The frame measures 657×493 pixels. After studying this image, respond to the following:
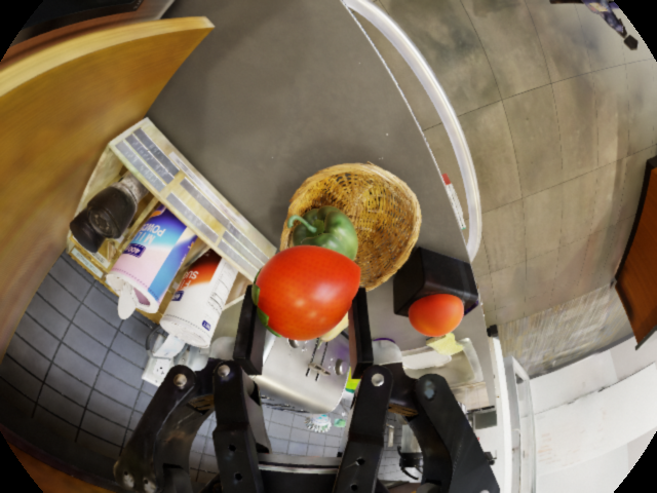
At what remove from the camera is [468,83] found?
2.733ft

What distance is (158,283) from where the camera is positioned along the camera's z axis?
25.2cm

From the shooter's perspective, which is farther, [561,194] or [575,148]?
[561,194]

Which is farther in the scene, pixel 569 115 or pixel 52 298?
pixel 569 115

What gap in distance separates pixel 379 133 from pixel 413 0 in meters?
0.919

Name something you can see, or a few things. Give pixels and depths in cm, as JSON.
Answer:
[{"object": "red fruit", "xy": [292, 293], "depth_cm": 9.6}, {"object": "brown basket", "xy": [360, 195], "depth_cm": 32.4}]

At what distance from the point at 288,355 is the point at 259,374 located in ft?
1.174

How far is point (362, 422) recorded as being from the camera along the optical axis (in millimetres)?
70

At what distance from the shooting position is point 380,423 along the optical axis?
70mm

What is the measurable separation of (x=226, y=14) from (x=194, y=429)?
339mm

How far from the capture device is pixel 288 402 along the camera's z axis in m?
0.452

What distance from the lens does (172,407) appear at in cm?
6.9

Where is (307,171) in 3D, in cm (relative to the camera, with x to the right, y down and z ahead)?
(-2.7, -9.6, 31.9)

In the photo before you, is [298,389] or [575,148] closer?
[298,389]

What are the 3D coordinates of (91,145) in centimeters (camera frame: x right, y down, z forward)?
(-25.9, -11.1, 18.4)

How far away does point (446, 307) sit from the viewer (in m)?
0.326

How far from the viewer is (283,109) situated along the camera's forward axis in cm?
26.2

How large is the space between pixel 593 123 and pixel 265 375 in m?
1.755
